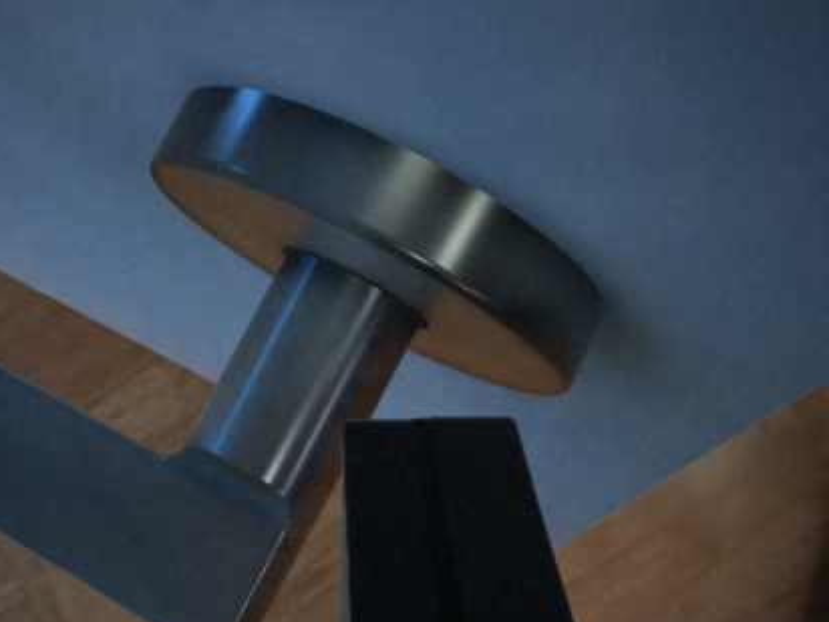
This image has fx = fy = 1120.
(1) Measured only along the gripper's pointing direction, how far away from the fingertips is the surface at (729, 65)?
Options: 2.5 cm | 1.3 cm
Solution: 1.3 cm
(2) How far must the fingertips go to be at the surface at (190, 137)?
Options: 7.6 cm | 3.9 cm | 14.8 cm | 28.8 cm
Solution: 7.6 cm
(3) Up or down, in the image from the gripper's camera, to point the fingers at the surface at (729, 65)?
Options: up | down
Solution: up
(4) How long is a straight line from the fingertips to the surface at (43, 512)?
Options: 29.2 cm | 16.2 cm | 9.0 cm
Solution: 9.0 cm
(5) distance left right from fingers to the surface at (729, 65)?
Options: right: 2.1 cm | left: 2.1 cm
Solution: right: 2.1 cm
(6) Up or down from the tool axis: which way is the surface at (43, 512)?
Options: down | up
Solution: down
